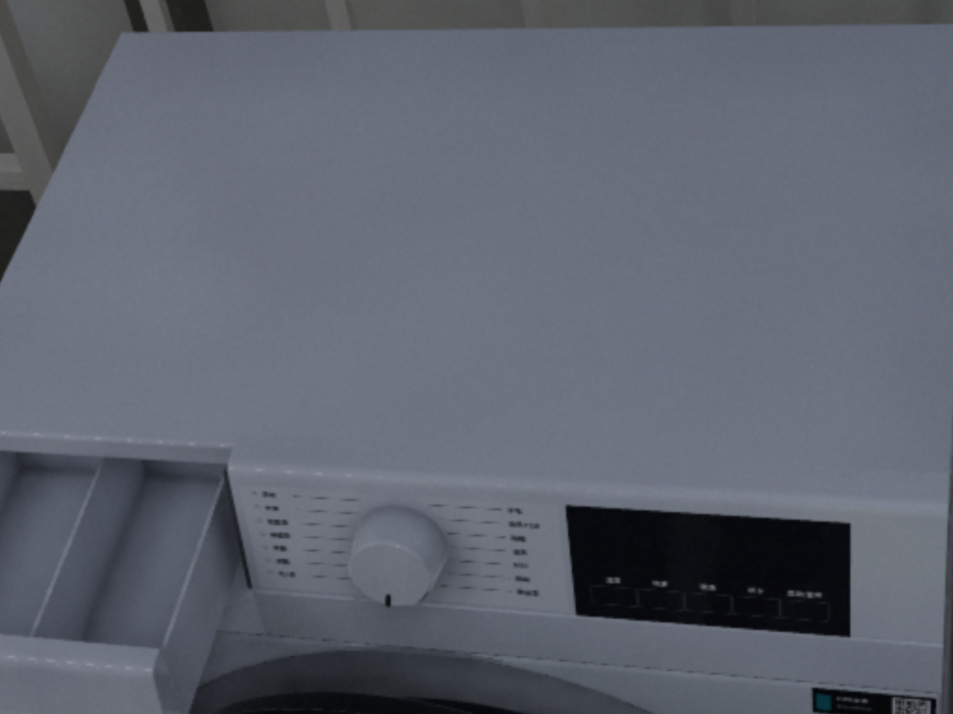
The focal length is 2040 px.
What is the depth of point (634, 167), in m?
1.278
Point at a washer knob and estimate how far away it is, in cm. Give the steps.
Pixel: (397, 561)
Edges: (373, 599), (418, 510)
Size in the image = √((418 - 373)² + (599 - 510)²) = 100 px
Physical size ≈ 5.7 cm
Depth = focal length · physical size / size in the image = 2040 · 5.7 / 100 = 116.3 cm
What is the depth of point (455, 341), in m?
1.203
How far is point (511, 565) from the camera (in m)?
1.152
